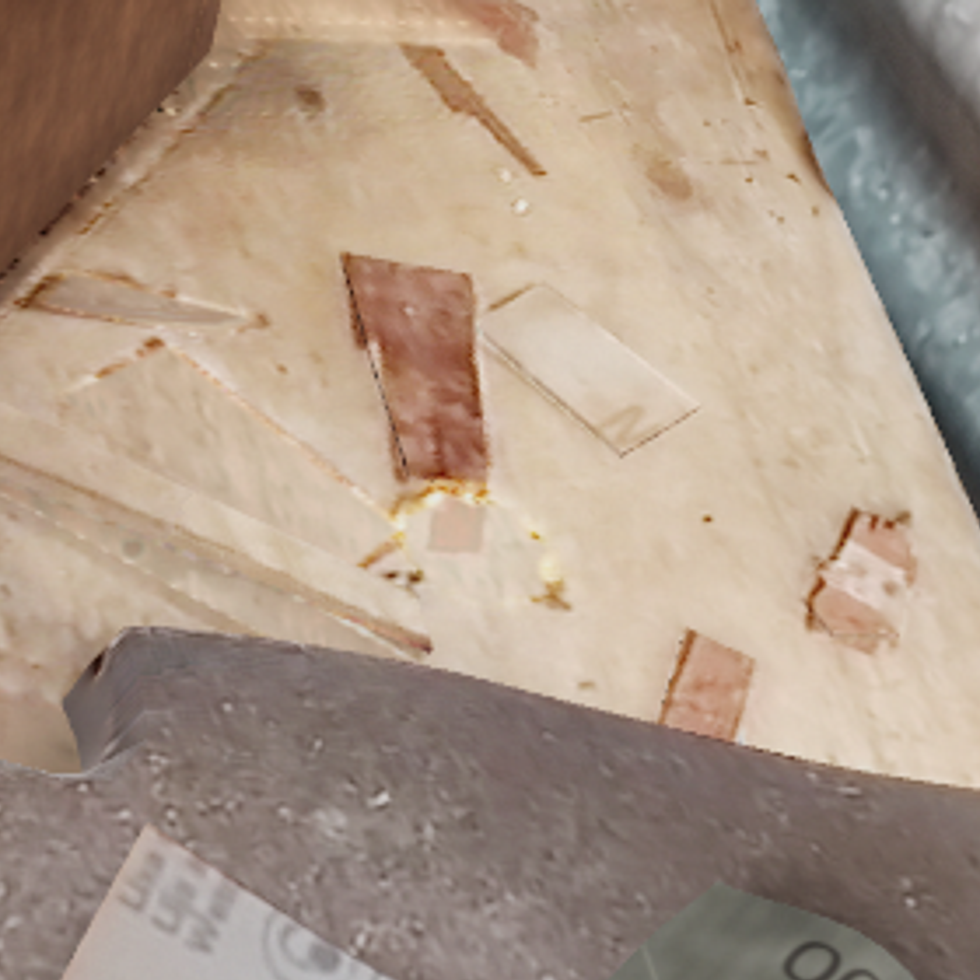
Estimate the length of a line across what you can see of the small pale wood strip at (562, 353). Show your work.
Actual size ≈ 4.5 cm
Endpoints: (504, 307), (664, 433)
Size in the image = √((664 - 504)² + (433 - 307)²) = 204 px
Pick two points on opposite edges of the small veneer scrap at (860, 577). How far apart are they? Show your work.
Actual size ≈ 1.9 cm
Endpoints: (823, 559), (906, 600)
Size in the image = √((906 - 823)² + (600 - 559)²) = 93 px
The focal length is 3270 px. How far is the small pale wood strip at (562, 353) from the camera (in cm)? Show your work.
Depth = focal length · actual size / size in the image = 3270 · 4.5 / 204 = 72.1 cm
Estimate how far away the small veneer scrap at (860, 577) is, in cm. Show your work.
Depth = focal length · actual size / size in the image = 3270 · 1.9 / 93 = 66.8 cm
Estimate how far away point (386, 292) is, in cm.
68.7
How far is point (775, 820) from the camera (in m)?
0.60
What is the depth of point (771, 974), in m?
0.56
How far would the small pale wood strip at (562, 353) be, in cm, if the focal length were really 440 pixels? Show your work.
Depth = focal length · actual size / size in the image = 440 · 4.5 / 204 = 9.7 cm
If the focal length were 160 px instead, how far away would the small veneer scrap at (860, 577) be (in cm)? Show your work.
Depth = focal length · actual size / size in the image = 160 · 1.9 / 93 = 3.3 cm
